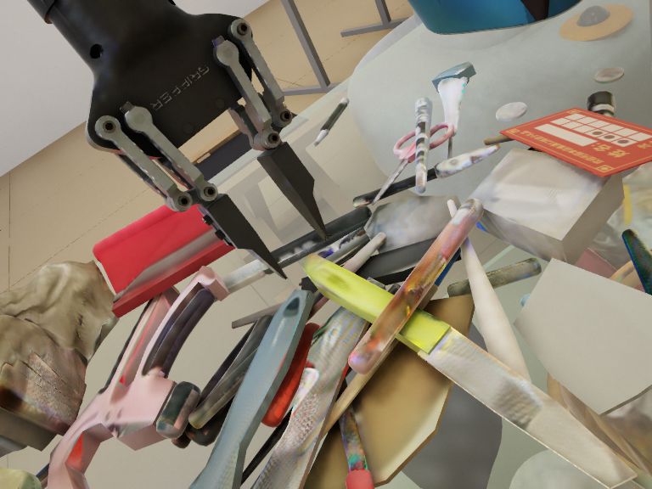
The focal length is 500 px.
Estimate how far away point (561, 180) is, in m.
0.257
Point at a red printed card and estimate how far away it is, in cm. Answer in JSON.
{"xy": [612, 140], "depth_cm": 26.7}
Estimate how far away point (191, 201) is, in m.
0.240
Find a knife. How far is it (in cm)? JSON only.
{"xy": [487, 375], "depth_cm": 20.4}
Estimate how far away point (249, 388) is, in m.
0.247
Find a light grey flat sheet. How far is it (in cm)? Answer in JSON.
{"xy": [601, 323], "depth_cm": 20.8}
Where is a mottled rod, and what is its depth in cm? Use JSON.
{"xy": [386, 328], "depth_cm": 22.2}
